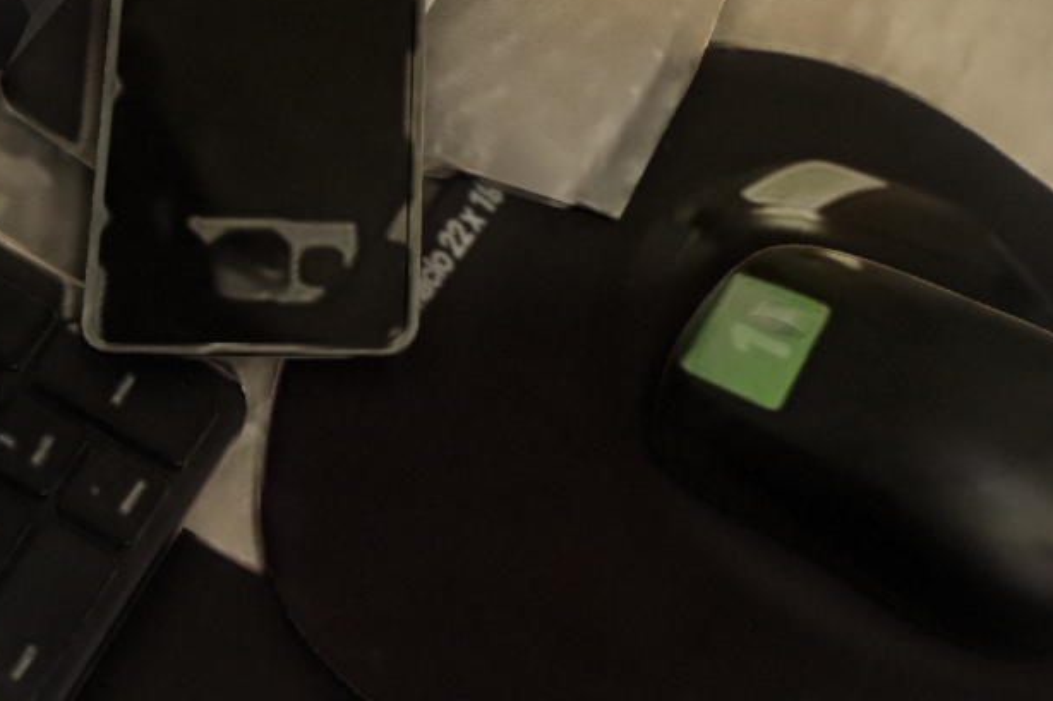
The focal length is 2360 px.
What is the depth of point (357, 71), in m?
0.497
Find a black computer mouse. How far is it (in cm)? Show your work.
Position in the image: (848, 420)
Edge pixels: (849, 575), (1004, 312)
Apparent span = √((1004 - 849)² + (575 - 312)²) = 305 px
Physical span ≈ 6.0 cm
Distance from the camera = focal length · physical span / apparent span = 2360 · 6.0 / 305 = 46.4 cm
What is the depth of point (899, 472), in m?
0.440
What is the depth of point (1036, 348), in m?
0.452
